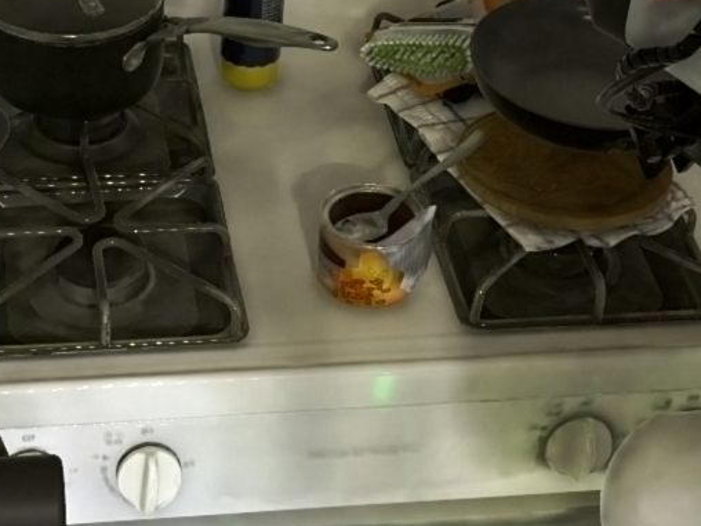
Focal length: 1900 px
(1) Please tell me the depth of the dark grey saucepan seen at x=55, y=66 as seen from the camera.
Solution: About 1.6 metres
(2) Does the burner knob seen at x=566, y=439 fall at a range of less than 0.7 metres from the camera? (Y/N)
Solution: N
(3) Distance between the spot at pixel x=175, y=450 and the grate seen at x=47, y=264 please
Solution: About 0.2 metres
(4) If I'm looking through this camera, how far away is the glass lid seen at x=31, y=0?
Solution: About 1.6 metres
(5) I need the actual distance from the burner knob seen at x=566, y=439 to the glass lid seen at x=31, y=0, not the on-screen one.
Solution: About 0.6 metres
